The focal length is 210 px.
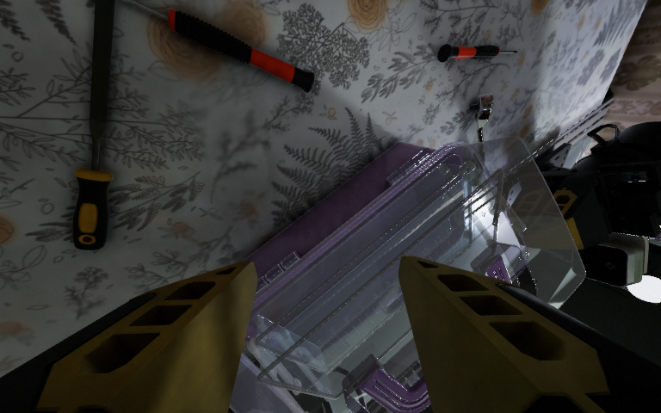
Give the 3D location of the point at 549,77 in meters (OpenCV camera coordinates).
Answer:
(0.359, -0.213, 0.342)

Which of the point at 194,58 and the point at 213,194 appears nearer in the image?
the point at 194,58

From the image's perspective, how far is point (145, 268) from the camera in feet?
0.611

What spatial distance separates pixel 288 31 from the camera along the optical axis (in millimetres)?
159

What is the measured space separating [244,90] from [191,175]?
8.1cm

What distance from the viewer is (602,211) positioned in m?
0.200

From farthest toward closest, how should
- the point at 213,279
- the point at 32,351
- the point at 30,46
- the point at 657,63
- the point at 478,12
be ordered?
the point at 657,63, the point at 478,12, the point at 32,351, the point at 30,46, the point at 213,279

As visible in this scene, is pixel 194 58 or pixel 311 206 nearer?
pixel 194 58

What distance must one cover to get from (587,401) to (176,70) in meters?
0.216

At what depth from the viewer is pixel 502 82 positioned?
0.966ft

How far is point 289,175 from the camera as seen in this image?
8.26 inches

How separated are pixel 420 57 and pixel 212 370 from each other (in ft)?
0.949

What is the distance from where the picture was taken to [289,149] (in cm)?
19.8

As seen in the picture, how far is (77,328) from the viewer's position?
0.598ft

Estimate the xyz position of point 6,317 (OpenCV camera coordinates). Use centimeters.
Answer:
(-24.3, 8.3, 15.6)

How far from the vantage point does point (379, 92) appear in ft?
0.707

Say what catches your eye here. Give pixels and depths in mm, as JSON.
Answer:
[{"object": "ratchet wrench", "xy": [482, 117], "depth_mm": 276}]

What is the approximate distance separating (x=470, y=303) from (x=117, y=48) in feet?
0.715
